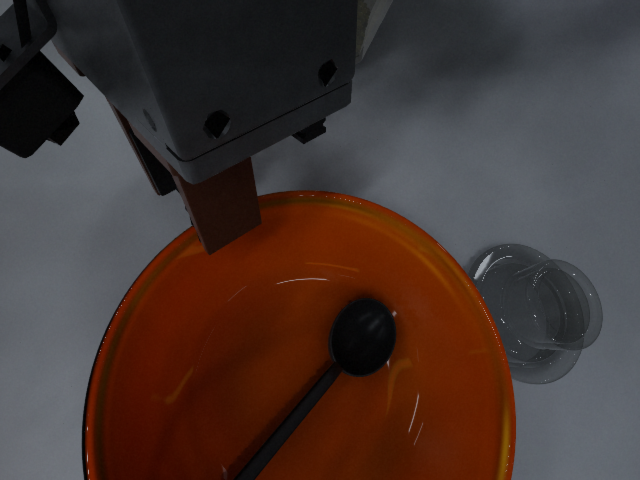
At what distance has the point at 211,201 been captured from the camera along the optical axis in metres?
0.138

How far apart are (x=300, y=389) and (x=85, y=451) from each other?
111 millimetres

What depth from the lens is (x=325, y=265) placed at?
0.238m

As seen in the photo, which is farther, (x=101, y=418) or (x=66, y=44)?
(x=101, y=418)

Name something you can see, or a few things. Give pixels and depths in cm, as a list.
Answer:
- black scoop (354, 332): 23.9 cm

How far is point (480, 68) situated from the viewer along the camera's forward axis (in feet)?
1.215

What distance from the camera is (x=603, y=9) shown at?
0.464 m

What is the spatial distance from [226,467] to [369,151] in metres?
0.234

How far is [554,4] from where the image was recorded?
17.26 inches

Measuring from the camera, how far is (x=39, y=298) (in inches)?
8.36

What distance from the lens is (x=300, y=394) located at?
0.222m

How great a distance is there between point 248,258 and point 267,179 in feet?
0.255

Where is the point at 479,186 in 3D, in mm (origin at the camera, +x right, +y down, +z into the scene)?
(135, -45, 324)

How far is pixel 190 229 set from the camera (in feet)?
0.591

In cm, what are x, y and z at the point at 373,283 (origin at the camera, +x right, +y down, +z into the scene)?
(3.4, 2.7, 24.1)

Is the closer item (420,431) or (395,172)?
(420,431)

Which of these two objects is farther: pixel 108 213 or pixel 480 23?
pixel 480 23

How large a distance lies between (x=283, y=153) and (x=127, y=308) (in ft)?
0.529
